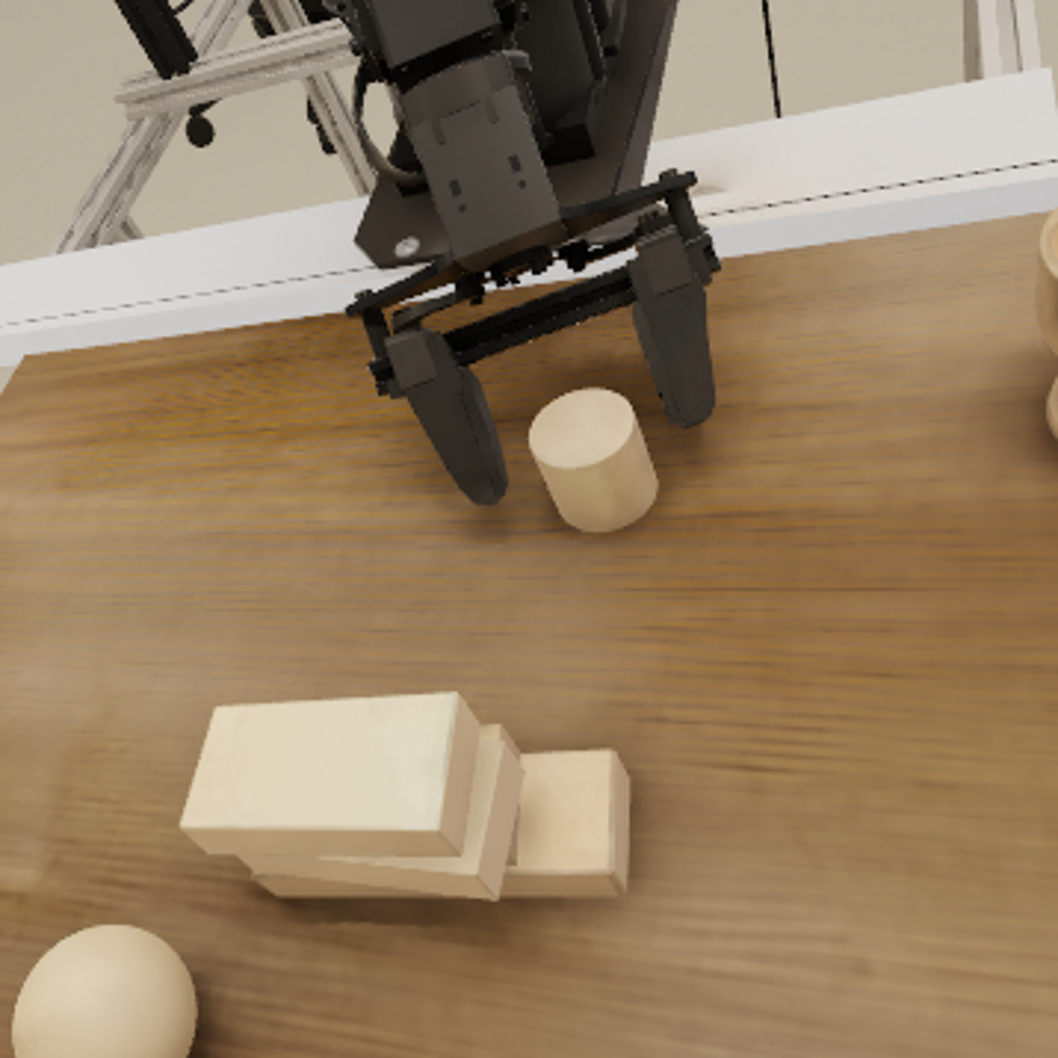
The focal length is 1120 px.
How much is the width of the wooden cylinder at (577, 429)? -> 0.029 m
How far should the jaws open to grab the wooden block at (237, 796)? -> 0.033 m
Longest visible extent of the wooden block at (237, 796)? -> 0.062 m
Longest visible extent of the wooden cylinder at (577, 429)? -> 0.041 m
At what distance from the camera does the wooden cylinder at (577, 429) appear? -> 0.306 m
